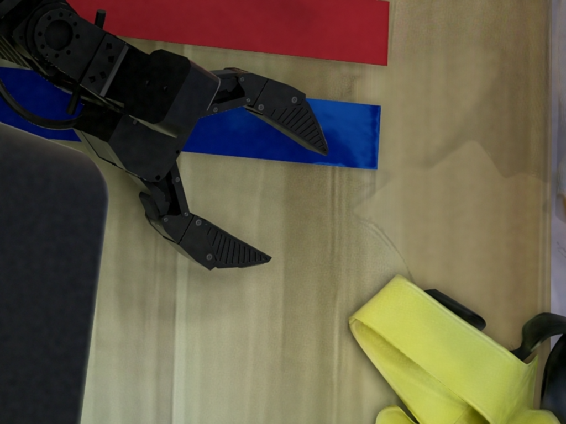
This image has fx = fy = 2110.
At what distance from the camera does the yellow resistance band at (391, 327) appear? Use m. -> Its depth is about 1.57 metres.
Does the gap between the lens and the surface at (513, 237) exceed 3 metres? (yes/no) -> No.
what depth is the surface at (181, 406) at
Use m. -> It's roughly 1.56 metres from the lens.
